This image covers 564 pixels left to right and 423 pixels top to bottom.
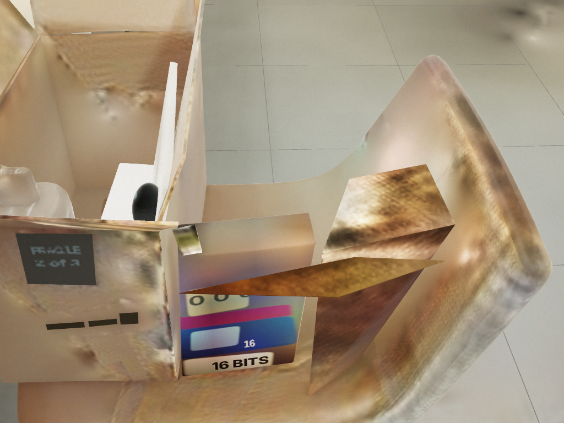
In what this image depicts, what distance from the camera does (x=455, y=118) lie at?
2.383 feet

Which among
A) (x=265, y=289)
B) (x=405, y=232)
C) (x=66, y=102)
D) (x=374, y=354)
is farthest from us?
(x=66, y=102)

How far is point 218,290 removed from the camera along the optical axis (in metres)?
0.532

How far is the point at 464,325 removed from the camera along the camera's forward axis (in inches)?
23.84

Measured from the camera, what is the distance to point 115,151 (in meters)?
0.921

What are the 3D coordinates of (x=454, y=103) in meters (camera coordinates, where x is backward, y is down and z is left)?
(-0.739, -0.127, -0.203)

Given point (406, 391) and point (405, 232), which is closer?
point (405, 232)

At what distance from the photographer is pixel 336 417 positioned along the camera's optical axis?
692 millimetres

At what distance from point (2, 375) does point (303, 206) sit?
1.518ft

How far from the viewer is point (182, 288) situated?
0.623 m

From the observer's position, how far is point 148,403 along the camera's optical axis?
2.313 ft

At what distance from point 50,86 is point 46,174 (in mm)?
117

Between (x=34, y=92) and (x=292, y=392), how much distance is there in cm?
48.2

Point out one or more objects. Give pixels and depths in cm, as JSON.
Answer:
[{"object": "small box", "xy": [381, 231], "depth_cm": 58.0}]

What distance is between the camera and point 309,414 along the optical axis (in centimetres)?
70.0

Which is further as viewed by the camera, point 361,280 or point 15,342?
point 15,342

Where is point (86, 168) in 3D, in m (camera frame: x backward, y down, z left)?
(-0.940, -0.065, 0.292)

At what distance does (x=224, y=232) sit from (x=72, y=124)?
0.389m
